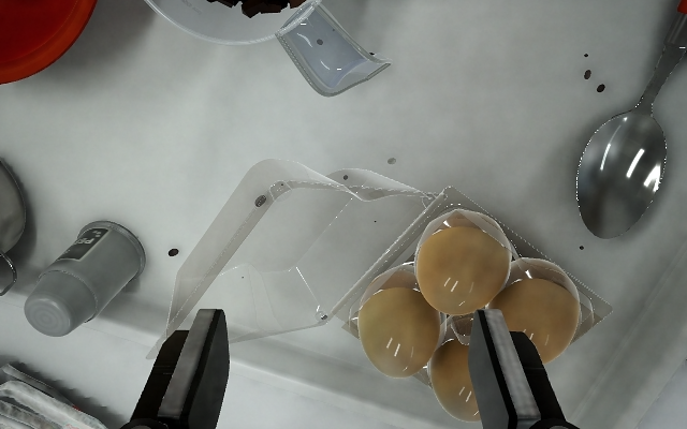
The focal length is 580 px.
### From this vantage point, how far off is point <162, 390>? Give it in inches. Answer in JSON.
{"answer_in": 5}

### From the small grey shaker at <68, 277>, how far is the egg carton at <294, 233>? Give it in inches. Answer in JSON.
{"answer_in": 5}

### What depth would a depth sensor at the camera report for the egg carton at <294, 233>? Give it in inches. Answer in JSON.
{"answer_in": 11}

